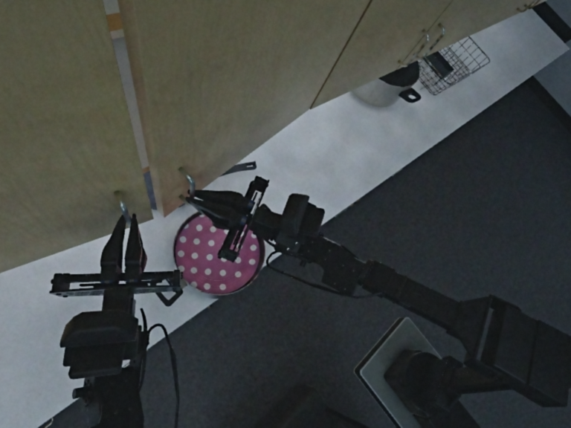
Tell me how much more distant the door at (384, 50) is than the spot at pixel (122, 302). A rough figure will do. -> 0.38 m
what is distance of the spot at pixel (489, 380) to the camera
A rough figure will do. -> 0.49 m
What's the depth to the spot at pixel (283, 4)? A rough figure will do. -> 0.34 m
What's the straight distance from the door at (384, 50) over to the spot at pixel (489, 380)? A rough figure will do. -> 0.72 m
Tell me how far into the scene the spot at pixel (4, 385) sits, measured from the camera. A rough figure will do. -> 0.67 m
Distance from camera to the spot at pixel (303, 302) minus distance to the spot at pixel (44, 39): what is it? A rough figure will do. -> 1.62 m
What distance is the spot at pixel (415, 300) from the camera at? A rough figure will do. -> 0.45 m
